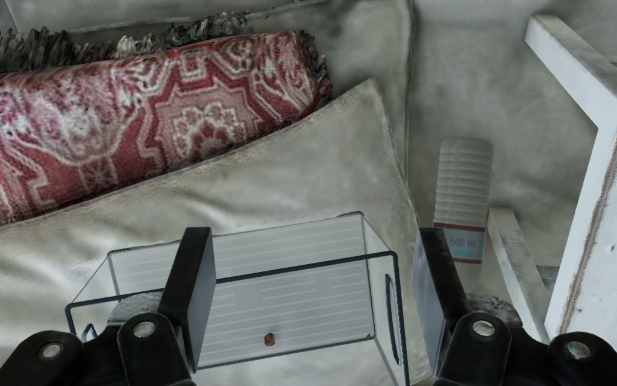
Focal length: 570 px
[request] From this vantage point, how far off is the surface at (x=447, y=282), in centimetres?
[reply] Close to 14.2 centimetres.
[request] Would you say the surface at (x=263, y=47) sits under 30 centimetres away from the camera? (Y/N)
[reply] N
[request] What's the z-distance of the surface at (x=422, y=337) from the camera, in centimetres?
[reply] Approximately 63.2 centimetres.
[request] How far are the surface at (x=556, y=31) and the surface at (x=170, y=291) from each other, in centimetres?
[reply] Roughly 52.1 centimetres in a straight line.
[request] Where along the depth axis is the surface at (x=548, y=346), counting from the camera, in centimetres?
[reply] About 12.4 centimetres from the camera.
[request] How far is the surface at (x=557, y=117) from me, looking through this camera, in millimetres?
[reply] About 641 millimetres from the camera.
